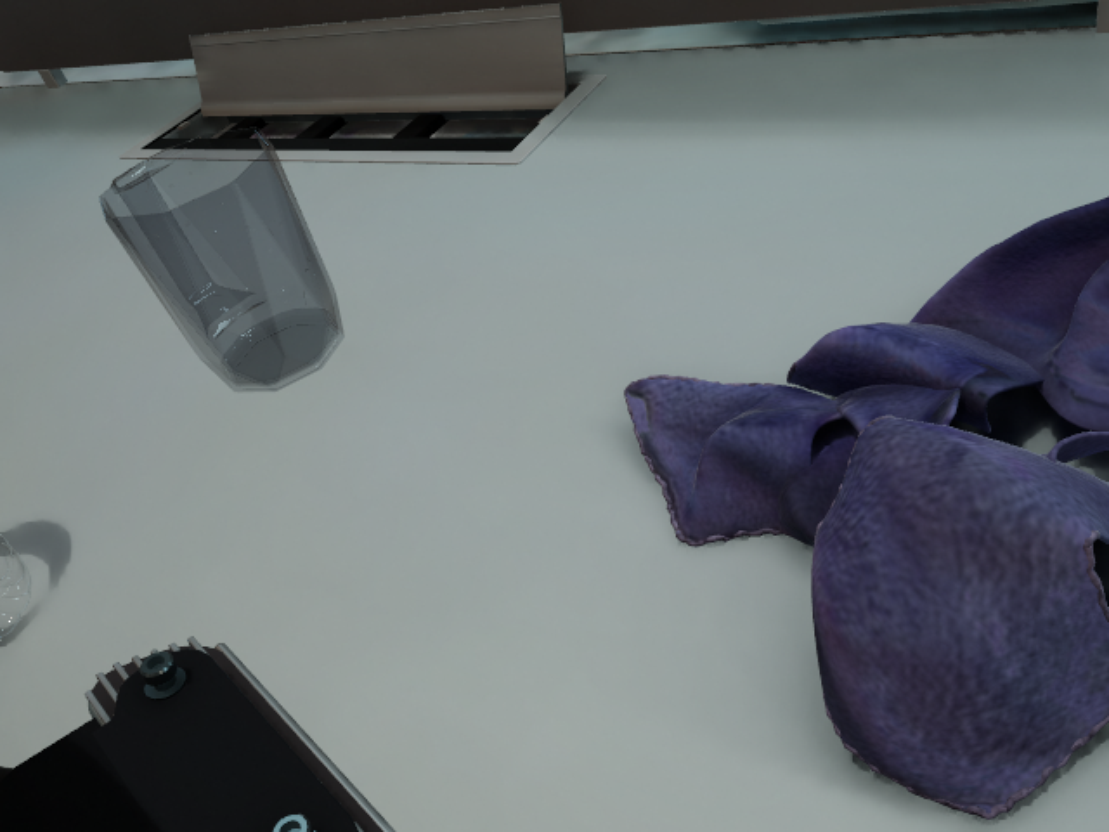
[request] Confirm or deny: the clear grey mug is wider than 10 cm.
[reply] no
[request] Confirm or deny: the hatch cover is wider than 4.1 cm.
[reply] yes
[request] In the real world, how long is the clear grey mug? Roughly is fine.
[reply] Lengthwise, the clear grey mug comes in at around 12 cm.
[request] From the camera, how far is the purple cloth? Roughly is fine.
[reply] The purple cloth sits 24 cm from the camera.
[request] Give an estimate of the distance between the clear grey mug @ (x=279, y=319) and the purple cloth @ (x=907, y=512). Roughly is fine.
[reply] Between the clear grey mug @ (x=279, y=319) and the purple cloth @ (x=907, y=512), the distance is 30 cm.
